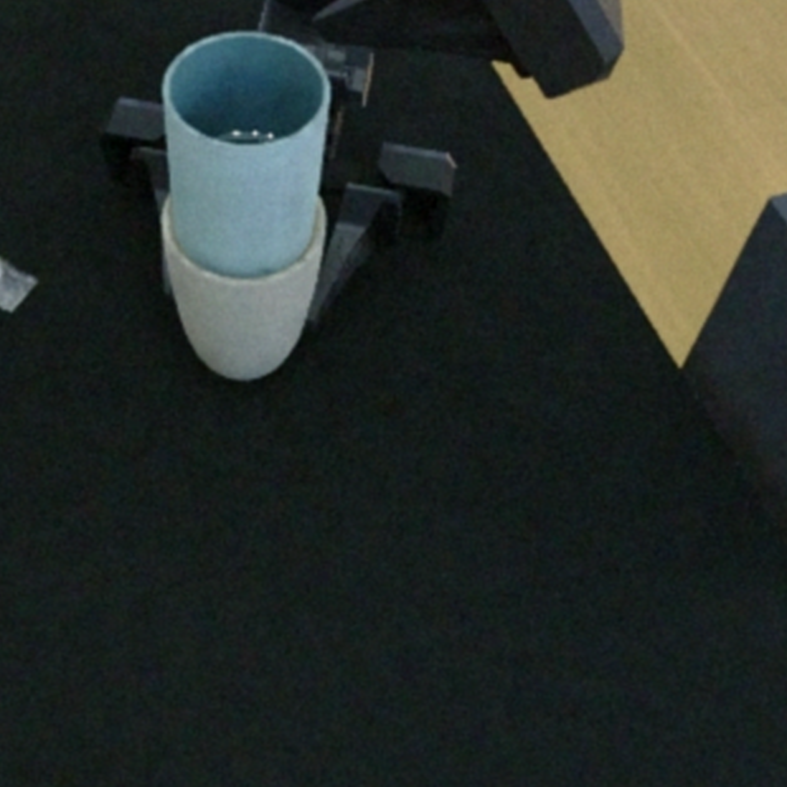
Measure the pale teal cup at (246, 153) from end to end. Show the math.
Physical size ≈ 11.1 cm
Edge pixels: (246, 33), (246, 278)
Size in the image = 278 - 33 = 245 px
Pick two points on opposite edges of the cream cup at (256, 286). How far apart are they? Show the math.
Physical size ≈ 6.8 cm
Edge pixels: (173, 284), (314, 289)
Size in the image = √((314 - 173)² + (289 - 284)²) = 141 px
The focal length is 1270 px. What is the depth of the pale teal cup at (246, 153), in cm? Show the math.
Distance from the camera = focal length · physical size / size in the image = 1270 · 11.1 / 245 = 57.5 cm
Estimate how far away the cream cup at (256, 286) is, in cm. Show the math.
Distance from the camera = focal length · physical size / size in the image = 1270 · 6.8 / 141 = 61.2 cm
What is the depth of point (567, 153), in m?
1.724
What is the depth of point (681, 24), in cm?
188.9
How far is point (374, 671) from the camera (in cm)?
58.1
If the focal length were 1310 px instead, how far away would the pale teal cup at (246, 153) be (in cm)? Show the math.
Distance from the camera = focal length · physical size / size in the image = 1310 · 11.1 / 245 = 59.4 cm
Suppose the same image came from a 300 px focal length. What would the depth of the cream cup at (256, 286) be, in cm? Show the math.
Distance from the camera = focal length · physical size / size in the image = 300 · 6.8 / 141 = 14.5 cm
